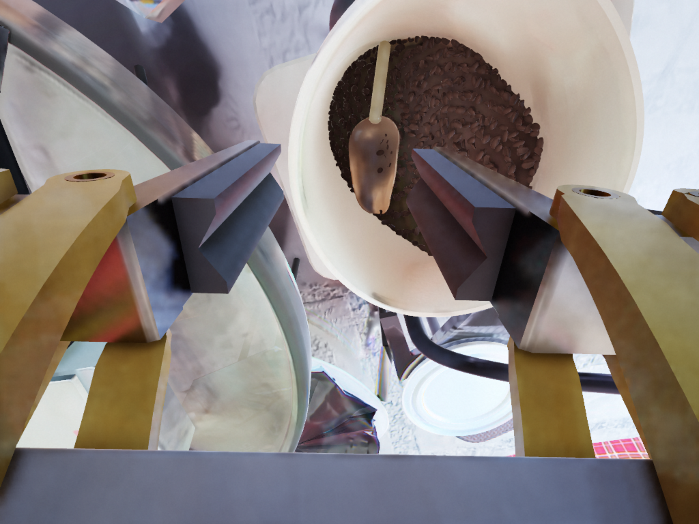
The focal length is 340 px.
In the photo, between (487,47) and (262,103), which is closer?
(487,47)

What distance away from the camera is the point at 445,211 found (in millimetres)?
92

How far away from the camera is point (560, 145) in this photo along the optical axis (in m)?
0.292

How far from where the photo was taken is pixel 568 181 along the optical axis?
0.284 meters

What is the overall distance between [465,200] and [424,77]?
368mm

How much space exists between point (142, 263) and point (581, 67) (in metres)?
0.293

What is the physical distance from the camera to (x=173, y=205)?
0.060 meters

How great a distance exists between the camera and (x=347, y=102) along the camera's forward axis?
17.02 inches

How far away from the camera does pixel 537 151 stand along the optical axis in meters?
0.319

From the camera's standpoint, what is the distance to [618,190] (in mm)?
240

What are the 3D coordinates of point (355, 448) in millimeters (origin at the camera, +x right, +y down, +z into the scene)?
(14, 390, 705)

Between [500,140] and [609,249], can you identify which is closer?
[609,249]

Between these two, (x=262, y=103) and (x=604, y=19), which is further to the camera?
(x=262, y=103)

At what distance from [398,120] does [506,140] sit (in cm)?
12.6

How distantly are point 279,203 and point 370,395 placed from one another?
0.626 metres

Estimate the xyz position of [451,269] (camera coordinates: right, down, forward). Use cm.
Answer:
(2.2, 0.2, 7.4)

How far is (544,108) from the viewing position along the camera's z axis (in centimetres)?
29.8

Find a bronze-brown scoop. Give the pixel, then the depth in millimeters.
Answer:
(362, 169), 415 millimeters
